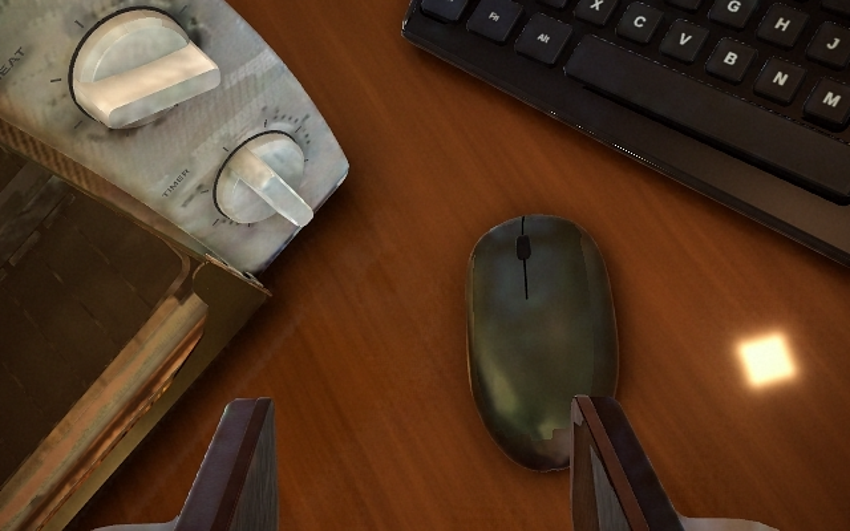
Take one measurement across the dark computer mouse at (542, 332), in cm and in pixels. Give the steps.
Physical span ≈ 9.2 cm
Edges: (542, 215), (542, 471)
Span in the image = 471 - 215 = 256 px
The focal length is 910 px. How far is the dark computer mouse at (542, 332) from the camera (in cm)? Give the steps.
Distance = focal length · physical span / span in the image = 910 · 9.2 / 256 = 32.7 cm
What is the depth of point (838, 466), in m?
0.29
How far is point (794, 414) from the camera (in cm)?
30.4
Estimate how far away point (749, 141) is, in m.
0.32
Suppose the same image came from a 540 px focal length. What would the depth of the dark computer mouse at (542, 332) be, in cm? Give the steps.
Distance = focal length · physical span / span in the image = 540 · 9.2 / 256 = 19.4 cm
